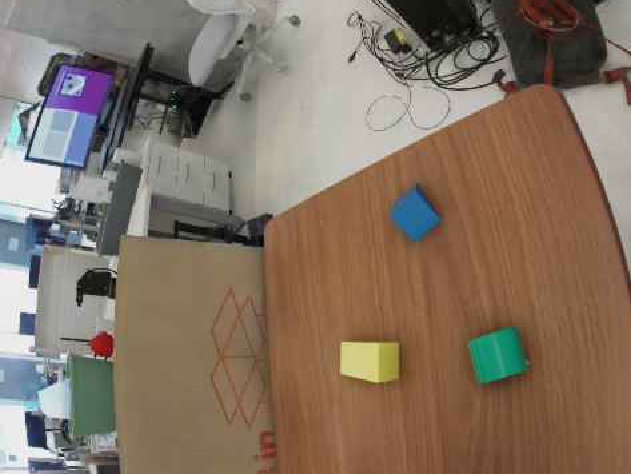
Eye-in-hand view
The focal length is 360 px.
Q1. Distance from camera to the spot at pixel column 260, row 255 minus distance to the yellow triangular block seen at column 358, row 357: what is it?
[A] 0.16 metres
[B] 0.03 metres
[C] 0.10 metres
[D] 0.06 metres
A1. [A]

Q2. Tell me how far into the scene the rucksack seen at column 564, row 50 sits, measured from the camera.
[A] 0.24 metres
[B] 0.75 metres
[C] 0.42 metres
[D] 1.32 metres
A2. [B]

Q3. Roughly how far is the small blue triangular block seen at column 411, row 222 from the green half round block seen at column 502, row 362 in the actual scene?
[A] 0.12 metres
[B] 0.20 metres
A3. [A]

